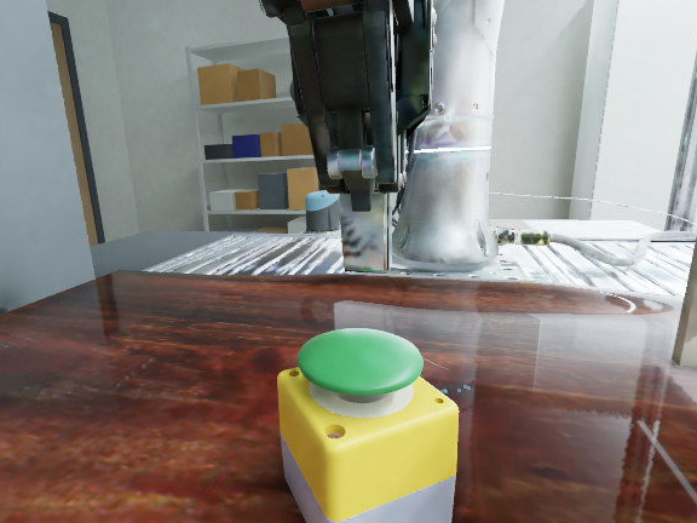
Of the two, the push-button box at (x=397, y=442) and the surface at (x=293, y=363), which is closest to the camera? The push-button box at (x=397, y=442).
How far into the scene is the surface at (x=439, y=233), counting from the camera? Roughly is fine. 23 inches.
Is the surface at (x=495, y=427) further away from the camera than the surface at (x=684, y=214)? No.
Work out how far the surface at (x=358, y=350) is from the camera's viewpoint. Roughly is fine. 7 inches.
